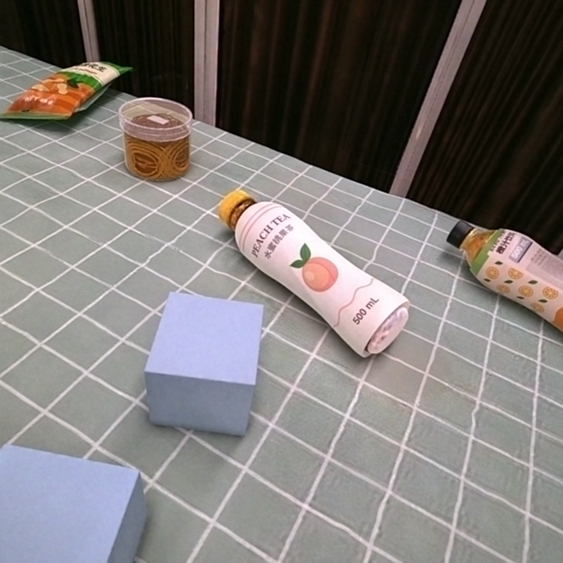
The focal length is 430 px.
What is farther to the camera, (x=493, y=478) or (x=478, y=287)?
(x=478, y=287)

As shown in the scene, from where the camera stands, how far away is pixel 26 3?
971mm

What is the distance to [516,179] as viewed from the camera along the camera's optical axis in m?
0.75

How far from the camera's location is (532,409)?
1.225 feet

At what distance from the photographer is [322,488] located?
0.976 feet

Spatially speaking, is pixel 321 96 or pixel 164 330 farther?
pixel 321 96

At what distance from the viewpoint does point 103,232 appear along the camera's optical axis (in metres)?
0.45

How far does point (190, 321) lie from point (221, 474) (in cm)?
10.6

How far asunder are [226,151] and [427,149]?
0.59 m

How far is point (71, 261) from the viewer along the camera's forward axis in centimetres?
41.0

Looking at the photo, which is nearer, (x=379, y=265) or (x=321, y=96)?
(x=379, y=265)

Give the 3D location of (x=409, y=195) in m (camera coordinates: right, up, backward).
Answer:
(0.327, 0.219, -1.089)

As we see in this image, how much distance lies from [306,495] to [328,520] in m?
0.02

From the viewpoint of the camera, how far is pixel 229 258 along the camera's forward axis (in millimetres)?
449

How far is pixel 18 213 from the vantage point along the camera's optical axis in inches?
17.44

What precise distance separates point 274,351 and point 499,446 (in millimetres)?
197

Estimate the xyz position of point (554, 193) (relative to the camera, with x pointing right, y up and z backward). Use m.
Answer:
(0.433, 0.139, -0.677)
